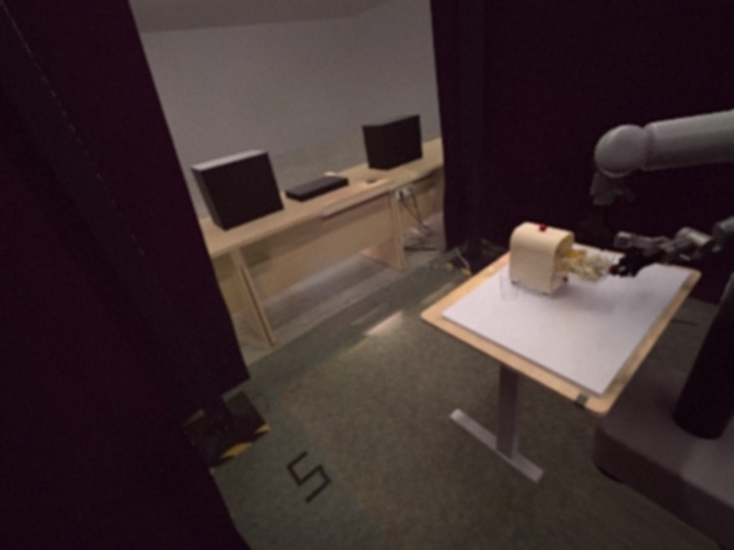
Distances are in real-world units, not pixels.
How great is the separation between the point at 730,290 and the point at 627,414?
0.553 meters

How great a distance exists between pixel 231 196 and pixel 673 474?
230.4 cm

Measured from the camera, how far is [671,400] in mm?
1225

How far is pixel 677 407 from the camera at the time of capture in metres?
1.144

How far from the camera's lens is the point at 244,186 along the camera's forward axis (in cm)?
207.2

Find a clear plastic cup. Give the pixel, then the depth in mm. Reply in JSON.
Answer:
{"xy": [509, 282], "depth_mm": 1130}

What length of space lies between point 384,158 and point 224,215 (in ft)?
4.319

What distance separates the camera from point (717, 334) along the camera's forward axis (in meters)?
0.955

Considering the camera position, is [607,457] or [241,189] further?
[241,189]

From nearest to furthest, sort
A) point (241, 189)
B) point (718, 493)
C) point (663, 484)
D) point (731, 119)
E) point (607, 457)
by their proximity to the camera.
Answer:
1. point (731, 119)
2. point (718, 493)
3. point (663, 484)
4. point (607, 457)
5. point (241, 189)

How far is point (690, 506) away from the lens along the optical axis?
103.6 centimetres

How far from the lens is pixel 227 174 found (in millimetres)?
1989

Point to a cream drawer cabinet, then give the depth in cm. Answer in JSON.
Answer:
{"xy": [542, 244], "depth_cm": 109.1}

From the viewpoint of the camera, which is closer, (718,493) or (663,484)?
(718,493)

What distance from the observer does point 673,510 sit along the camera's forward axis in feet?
3.574

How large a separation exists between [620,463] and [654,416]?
0.207 metres

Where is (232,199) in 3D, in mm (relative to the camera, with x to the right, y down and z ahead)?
(-817, -459, 2054)

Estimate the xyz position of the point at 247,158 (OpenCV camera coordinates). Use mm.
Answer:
(-721, -704, 2031)

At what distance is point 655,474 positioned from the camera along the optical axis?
3.552 feet
